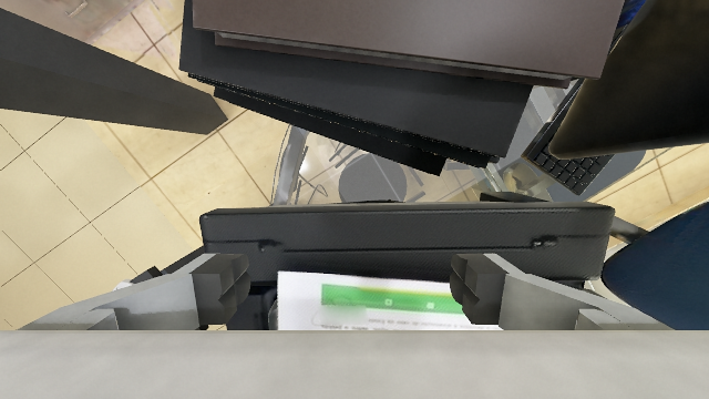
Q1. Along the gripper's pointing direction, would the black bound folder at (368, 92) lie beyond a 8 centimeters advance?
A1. Yep

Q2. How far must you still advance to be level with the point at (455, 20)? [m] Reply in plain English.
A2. The approach depth from the fingertips to the point at (455, 20) is about 0.099 meters.

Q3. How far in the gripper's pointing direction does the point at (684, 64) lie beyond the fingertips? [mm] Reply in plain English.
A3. Looking down the gripper's axis, the fingertips are behind the point at (684, 64) by 91 millimeters.

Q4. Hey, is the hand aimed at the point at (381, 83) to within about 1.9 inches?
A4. Nope

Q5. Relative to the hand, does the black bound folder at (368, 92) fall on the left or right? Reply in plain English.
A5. The side of the gripper that the black bound folder at (368, 92) is on is the right.

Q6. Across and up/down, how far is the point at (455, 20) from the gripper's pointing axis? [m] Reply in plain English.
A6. To line the gripper up with the point at (455, 20) in its own frame, it should move 0.074 meters to the right and 0.139 meters up.

